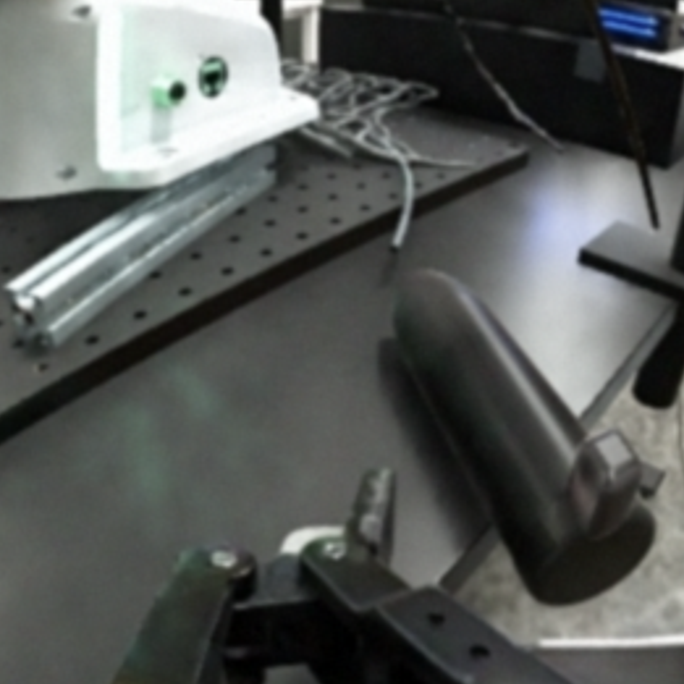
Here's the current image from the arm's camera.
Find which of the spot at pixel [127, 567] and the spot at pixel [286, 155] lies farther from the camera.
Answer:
spot at pixel [286, 155]
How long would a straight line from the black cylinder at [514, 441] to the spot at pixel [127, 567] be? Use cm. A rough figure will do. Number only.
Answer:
12
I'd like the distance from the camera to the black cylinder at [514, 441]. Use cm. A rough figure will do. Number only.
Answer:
18
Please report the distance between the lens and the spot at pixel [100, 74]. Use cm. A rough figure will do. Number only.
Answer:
27
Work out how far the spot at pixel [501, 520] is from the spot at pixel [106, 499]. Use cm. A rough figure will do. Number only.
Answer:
13
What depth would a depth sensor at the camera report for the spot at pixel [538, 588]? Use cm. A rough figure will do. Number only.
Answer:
16
